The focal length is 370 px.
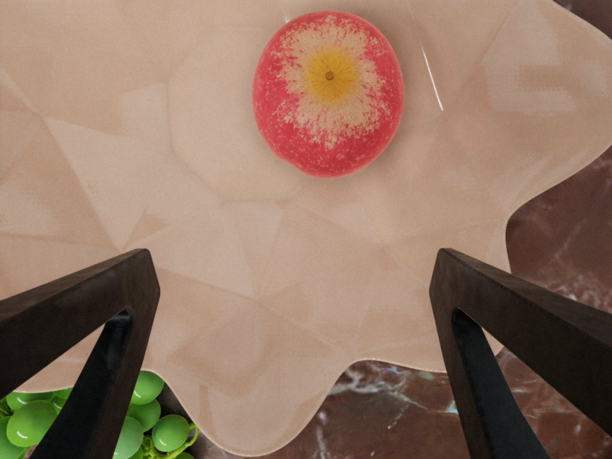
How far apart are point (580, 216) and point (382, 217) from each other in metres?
0.12

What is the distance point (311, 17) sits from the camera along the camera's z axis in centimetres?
12.2

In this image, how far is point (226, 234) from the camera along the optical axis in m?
0.18

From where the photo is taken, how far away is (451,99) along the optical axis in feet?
0.51

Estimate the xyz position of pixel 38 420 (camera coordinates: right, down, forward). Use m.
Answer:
(-0.110, 0.079, 0.150)

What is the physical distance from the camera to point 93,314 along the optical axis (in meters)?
0.06

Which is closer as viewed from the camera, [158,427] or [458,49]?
[458,49]

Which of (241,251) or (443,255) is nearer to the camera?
(443,255)

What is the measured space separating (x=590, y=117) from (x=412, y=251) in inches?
3.08

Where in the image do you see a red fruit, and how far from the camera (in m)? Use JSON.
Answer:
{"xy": [355, 83], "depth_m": 0.117}

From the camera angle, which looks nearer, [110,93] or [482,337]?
[482,337]

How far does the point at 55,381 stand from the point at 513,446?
0.14 metres

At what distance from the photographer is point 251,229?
17.8cm

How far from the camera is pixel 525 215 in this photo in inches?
7.83

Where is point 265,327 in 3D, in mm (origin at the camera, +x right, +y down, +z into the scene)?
(-18, 44, 163)

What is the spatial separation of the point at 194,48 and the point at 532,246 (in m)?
0.20

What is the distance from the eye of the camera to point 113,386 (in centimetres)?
7.1

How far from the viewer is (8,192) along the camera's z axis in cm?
13.9
